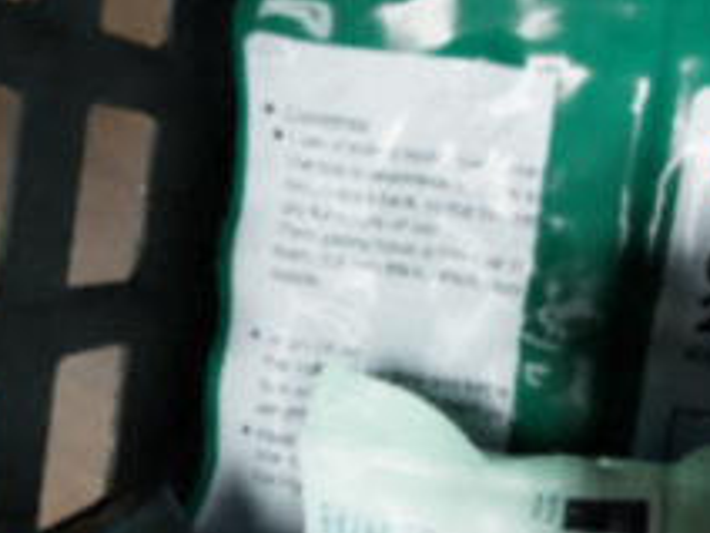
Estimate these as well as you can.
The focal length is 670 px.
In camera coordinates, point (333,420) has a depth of 10 cm.
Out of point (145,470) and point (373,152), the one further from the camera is point (145,470).
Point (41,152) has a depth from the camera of 10 cm.
